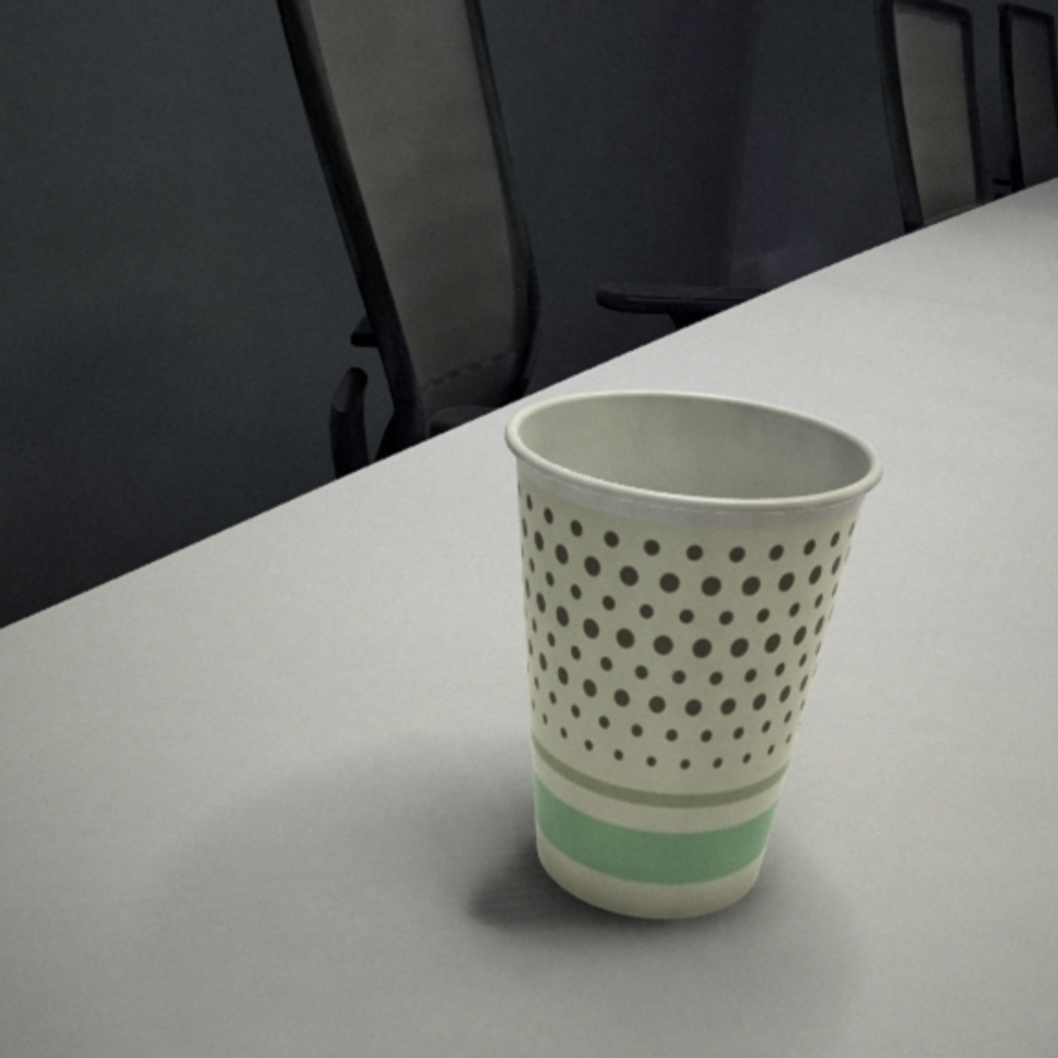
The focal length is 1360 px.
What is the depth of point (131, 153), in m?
1.778
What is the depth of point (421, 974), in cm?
30.6
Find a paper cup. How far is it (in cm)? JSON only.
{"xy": [731, 574], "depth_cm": 28.9}
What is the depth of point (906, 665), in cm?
47.9
